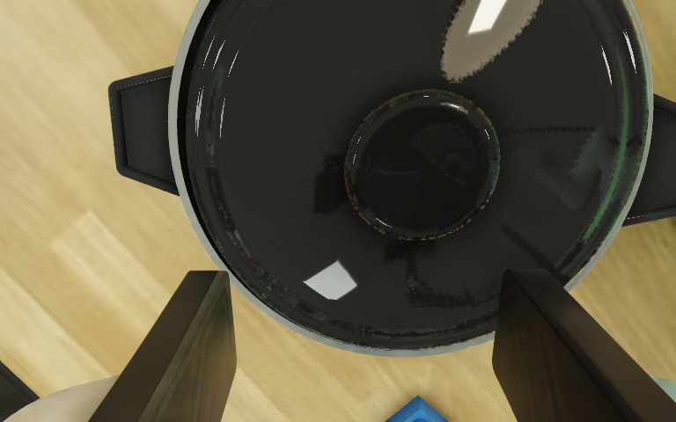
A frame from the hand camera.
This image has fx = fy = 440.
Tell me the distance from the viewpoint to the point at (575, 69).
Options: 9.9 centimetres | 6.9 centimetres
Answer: 9.9 centimetres
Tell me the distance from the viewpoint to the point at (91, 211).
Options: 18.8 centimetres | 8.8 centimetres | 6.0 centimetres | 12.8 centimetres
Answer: 18.8 centimetres
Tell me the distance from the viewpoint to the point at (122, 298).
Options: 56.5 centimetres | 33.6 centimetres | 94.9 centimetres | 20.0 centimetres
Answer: 20.0 centimetres
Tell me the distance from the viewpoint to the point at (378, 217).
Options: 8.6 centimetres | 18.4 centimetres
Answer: 8.6 centimetres
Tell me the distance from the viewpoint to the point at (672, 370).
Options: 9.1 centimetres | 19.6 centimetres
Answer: 19.6 centimetres
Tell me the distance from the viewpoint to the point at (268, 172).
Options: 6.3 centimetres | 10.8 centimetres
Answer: 10.8 centimetres
